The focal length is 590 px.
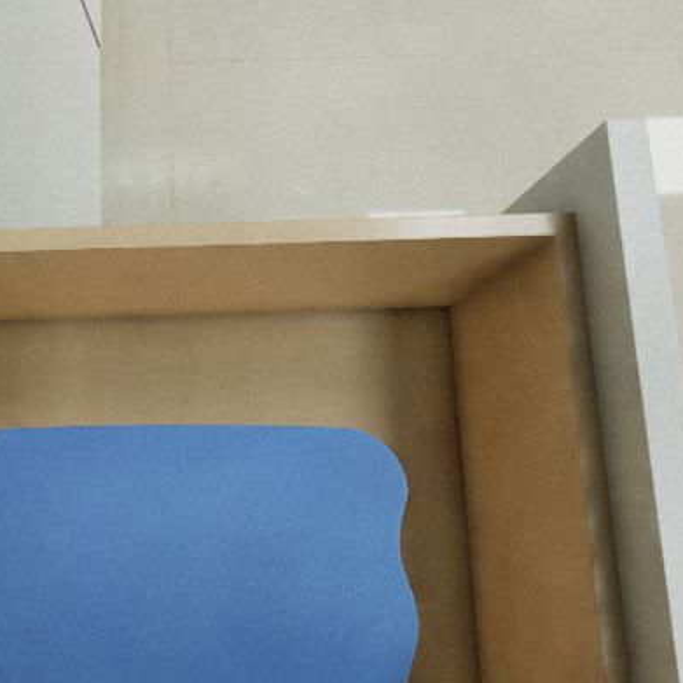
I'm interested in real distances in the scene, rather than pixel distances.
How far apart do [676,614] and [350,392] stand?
22.7 cm

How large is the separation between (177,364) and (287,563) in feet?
1.21

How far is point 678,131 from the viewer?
109.8 cm

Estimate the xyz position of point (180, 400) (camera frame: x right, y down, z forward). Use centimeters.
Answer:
(-11.9, 4.3, 40.7)

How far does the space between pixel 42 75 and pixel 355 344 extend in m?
0.44

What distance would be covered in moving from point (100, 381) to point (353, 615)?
38.1cm

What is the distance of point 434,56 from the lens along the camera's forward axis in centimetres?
104.9

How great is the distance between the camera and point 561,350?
0.31 meters

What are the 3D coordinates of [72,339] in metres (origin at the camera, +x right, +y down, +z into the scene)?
(-0.199, -0.001, 0.401)

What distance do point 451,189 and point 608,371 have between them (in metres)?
0.76

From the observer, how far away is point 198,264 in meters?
0.31

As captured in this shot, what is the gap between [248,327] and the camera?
0.43 meters

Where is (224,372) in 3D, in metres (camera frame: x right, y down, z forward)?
(-0.089, 0.024, 0.416)

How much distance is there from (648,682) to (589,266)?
0.18m

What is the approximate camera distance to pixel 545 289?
1.056 feet

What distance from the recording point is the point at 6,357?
39.0 centimetres

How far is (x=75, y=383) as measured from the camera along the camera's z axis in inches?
15.58

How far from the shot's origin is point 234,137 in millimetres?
963
